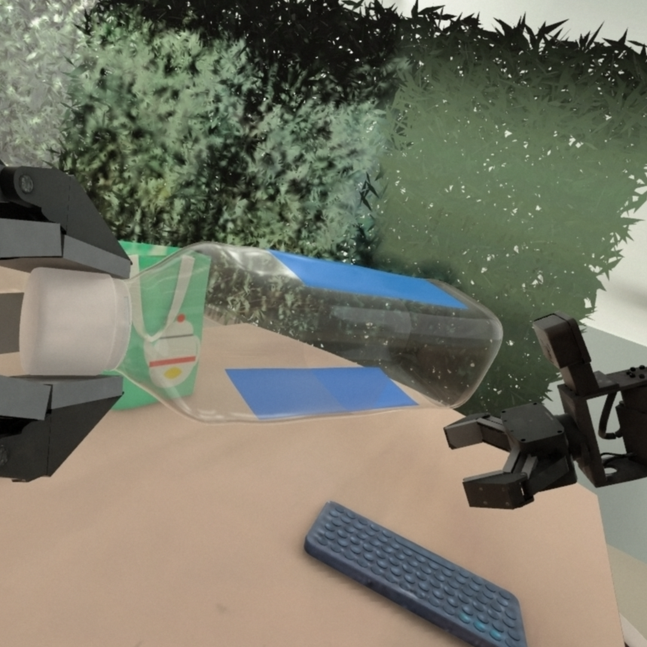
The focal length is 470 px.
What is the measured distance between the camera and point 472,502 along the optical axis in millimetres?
460

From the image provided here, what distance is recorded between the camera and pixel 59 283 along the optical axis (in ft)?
0.422

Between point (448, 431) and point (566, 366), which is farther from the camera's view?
point (448, 431)

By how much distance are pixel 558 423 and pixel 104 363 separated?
1.505 feet

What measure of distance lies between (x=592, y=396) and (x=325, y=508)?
390mm

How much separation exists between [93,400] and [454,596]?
60.9cm

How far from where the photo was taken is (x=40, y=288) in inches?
4.95

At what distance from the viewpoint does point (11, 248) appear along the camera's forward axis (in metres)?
0.099

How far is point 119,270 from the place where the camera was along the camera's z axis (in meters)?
0.146

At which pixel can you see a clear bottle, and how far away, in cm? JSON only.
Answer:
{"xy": [217, 331], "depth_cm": 14.3}

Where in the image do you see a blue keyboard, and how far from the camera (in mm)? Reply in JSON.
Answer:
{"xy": [376, 569], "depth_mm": 597}

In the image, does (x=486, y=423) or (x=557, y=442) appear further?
(x=486, y=423)

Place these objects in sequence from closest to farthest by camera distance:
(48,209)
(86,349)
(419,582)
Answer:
(48,209)
(86,349)
(419,582)

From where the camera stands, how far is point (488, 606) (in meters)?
0.610

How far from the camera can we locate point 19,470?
106 millimetres

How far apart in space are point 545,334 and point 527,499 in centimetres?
15.2

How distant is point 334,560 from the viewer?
59.4 centimetres

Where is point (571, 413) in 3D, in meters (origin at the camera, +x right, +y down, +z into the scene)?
(0.249, 0.089, 0.488)

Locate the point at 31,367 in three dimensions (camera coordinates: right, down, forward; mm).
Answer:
(-80, 12, 128)
